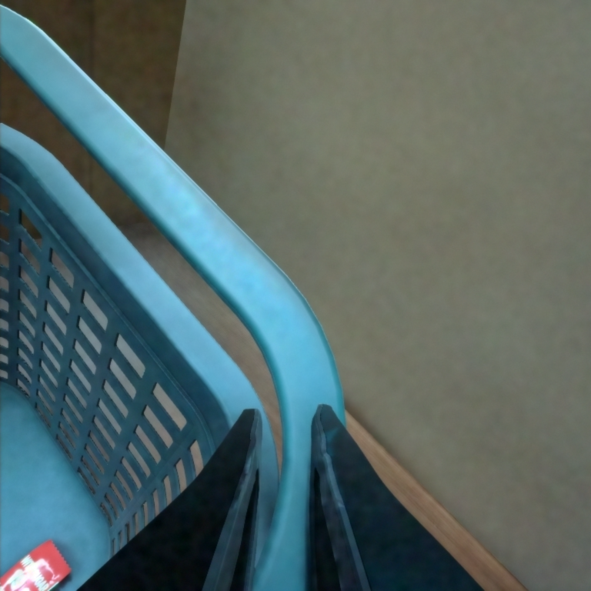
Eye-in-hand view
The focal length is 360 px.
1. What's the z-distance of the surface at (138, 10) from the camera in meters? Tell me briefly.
About 0.378 m.
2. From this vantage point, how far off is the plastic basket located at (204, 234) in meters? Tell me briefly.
Around 0.121 m.
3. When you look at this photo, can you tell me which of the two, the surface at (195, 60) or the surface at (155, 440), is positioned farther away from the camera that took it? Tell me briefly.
The surface at (195, 60) is further.
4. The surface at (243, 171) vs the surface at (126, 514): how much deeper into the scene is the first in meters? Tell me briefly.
Looks like 0.203 m.
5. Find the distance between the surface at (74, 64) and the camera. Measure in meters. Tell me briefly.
Depth: 0.151 m.
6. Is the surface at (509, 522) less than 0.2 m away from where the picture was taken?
No.
